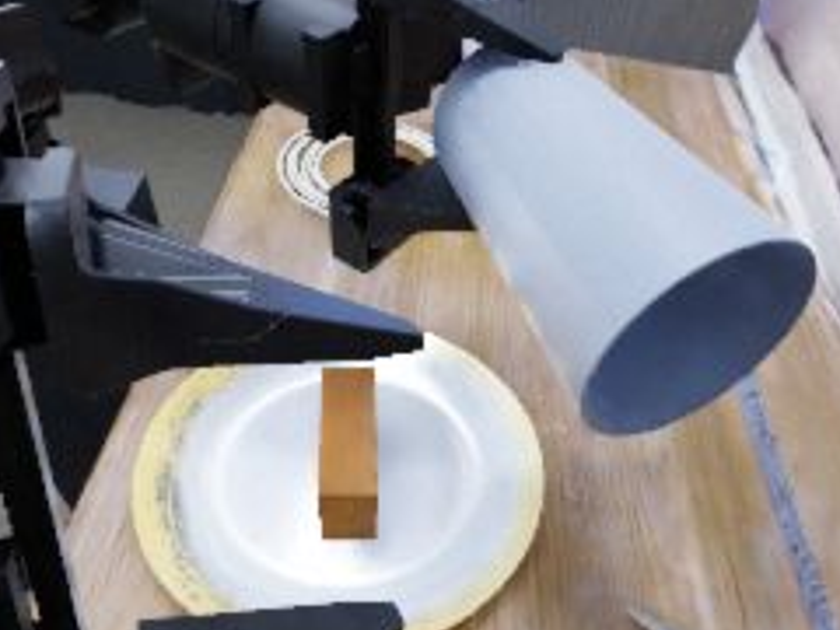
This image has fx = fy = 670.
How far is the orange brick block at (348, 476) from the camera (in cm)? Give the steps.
Real span ~ 11.0 cm
Edges: (348, 367), (348, 541)
Span in pixels = 541 - 367 = 174 px
Distance = focal length * real span / span in pixels = 670 * 11.0 / 174 = 42.4 cm
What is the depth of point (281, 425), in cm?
46.5
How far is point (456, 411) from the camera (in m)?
0.49
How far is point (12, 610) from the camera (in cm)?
12.7
